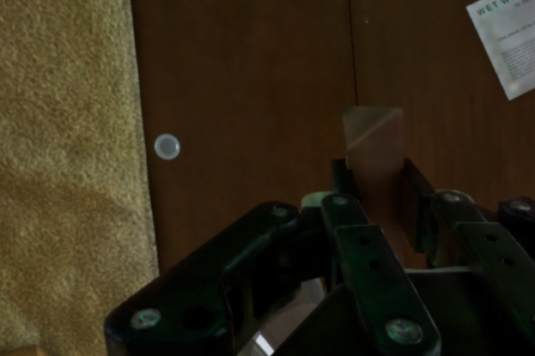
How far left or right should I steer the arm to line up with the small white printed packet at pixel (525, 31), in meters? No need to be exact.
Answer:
0.15 meters to the right
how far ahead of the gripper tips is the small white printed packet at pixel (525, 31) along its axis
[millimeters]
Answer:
About 158 millimeters
